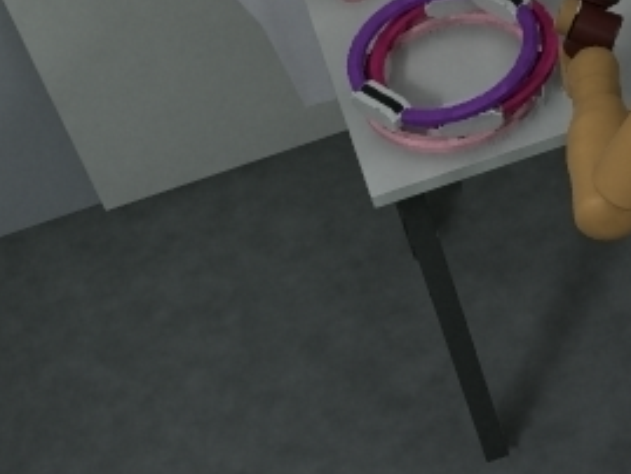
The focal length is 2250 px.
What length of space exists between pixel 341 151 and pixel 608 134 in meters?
1.453

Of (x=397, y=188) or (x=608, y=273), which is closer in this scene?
(x=397, y=188)

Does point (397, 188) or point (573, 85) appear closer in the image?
point (573, 85)

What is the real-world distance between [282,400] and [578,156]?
1193 mm

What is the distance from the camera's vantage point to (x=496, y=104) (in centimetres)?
315.1

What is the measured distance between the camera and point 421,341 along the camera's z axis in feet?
12.959

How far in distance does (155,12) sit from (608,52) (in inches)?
48.03

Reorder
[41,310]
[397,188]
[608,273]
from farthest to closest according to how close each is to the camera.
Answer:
[41,310]
[608,273]
[397,188]

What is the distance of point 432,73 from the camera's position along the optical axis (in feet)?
10.928

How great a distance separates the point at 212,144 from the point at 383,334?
546 mm

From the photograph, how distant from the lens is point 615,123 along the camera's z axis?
290.1 centimetres

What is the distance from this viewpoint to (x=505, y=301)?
3.960m

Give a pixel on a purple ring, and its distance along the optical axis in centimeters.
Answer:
(397, 111), 316.6 centimeters

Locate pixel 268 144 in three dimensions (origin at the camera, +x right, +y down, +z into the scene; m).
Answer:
(-0.089, -0.176, 4.290)

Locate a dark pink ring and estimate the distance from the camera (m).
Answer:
(543,17), 3.262 m

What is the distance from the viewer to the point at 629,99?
125.86 inches

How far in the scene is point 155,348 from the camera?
409.5 centimetres

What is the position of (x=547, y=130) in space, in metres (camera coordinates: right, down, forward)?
(0.329, -0.151, 3.198)

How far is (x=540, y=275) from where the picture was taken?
156.63 inches
